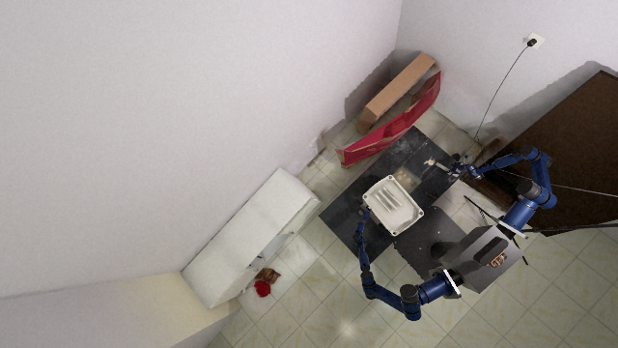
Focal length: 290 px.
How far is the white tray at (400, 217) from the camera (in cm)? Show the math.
True span ~ 39.4 cm
Edges: (374, 184), (410, 226)
Span in the image = sqrt((410 - 374)**2 + (226 - 184)**2) = 55 px
Distance from the camera = focal length * true span / span in the image = 290 * 39.4 / 55 = 207.7 cm
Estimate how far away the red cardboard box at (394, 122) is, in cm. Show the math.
True span ~ 102.9 cm
Edges: (341, 164), (440, 88)
Span in the image = sqrt((440 - 341)**2 + (164 - 88)**2) = 125 px
Distance from the camera = focal length * true span / span in the image = 290 * 102.9 / 125 = 238.7 cm
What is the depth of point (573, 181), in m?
1.880
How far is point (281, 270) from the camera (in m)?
2.782
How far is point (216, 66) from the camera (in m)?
1.218
